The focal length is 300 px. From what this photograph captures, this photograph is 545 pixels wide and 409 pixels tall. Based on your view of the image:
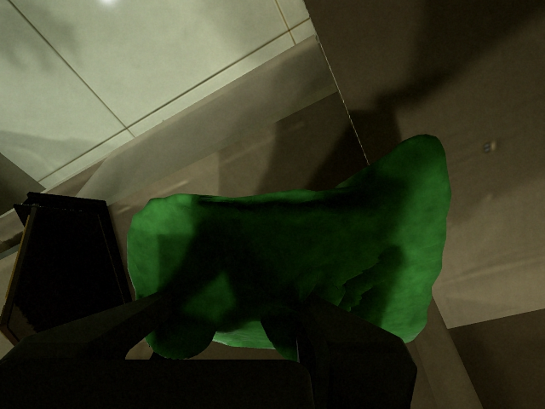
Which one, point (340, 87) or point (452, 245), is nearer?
point (340, 87)

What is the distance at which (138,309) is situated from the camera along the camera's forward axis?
9.6 cm

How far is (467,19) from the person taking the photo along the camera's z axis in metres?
0.118

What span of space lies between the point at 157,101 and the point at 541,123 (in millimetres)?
965

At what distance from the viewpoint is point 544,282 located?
0.227 meters

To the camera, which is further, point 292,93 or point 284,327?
point 292,93

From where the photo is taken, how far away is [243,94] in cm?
33.7

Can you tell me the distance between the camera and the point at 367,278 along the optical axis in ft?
0.389

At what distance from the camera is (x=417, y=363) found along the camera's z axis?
0.278 metres

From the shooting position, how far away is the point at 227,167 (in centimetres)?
26.4

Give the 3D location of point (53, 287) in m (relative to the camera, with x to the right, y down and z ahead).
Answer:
(-0.203, 0.077, 0.279)

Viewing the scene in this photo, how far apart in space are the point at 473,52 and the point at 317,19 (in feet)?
0.222

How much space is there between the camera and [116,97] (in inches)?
36.41

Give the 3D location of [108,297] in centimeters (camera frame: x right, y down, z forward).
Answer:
(-19.5, 11.1, 35.9)

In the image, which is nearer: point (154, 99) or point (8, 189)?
point (154, 99)

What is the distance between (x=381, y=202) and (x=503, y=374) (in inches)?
9.62

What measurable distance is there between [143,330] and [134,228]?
0.120 feet
